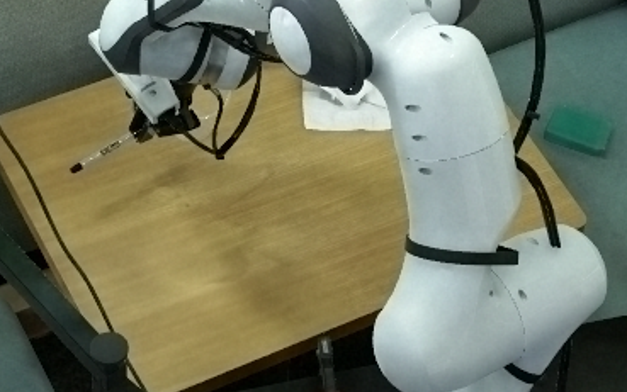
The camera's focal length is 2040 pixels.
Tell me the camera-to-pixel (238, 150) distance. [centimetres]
about 266 centimeters

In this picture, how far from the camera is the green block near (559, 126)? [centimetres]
about 307 centimeters

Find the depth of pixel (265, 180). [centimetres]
about 264 centimeters

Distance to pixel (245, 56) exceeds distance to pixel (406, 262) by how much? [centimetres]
about 30 centimeters

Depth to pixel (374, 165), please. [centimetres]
about 266 centimeters

